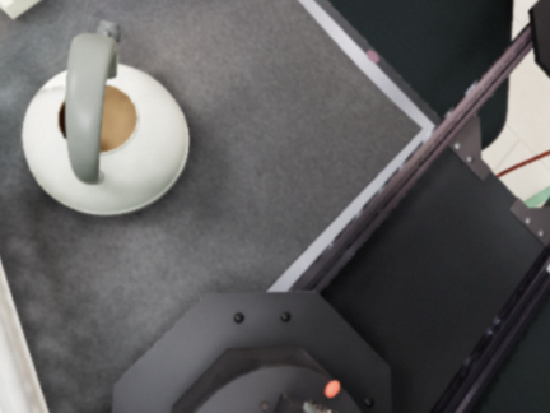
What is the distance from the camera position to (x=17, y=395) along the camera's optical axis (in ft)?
0.941

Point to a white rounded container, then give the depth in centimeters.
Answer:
[119, 119], 41.8 centimeters

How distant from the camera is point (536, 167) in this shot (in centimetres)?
136.9

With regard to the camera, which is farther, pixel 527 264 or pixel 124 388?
pixel 527 264

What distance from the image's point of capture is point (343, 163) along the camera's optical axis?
0.459m

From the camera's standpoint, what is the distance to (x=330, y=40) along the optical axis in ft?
1.563

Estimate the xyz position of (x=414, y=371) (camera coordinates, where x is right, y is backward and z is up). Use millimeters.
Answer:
(128, -442, -150)

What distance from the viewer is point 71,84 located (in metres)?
0.307

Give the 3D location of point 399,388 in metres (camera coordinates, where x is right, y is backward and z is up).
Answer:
(0.112, -0.438, -0.162)

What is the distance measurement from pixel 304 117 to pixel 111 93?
0.562 feet

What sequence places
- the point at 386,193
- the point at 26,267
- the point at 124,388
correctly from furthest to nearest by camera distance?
the point at 386,193 → the point at 26,267 → the point at 124,388

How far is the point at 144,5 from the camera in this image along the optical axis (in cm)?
45.0

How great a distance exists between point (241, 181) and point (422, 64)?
1.459ft

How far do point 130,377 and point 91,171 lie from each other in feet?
0.481

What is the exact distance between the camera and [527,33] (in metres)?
0.498

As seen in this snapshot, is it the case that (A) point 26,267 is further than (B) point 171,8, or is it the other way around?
(B) point 171,8

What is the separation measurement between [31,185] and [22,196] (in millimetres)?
11

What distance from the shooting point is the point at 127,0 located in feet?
1.469
